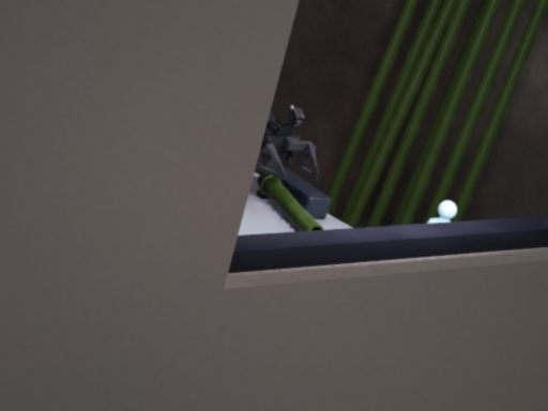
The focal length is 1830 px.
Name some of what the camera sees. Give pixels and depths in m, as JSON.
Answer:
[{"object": "green bamboo tube", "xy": [294, 209], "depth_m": 4.061}]

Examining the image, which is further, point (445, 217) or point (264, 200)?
point (264, 200)

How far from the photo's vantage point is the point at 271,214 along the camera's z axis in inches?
161.91

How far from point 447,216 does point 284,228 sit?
17.42 inches

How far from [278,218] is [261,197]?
0.394 feet

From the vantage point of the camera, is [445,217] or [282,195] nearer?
[445,217]

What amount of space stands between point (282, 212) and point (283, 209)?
0.048m

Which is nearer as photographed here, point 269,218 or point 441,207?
point 441,207

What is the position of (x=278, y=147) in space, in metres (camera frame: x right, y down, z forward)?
(0.010, -0.127, 3.987)

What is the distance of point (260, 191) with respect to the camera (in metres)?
4.215

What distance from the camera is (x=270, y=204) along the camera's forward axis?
13.706ft

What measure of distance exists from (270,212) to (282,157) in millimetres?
159

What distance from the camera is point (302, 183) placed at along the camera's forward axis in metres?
4.208

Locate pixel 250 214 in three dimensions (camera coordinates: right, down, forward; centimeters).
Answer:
(-5.1, 2.0, 407.6)

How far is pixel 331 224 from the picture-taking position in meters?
4.156

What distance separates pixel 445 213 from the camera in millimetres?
3748

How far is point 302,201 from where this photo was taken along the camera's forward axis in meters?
4.146

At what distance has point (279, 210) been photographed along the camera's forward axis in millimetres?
4158
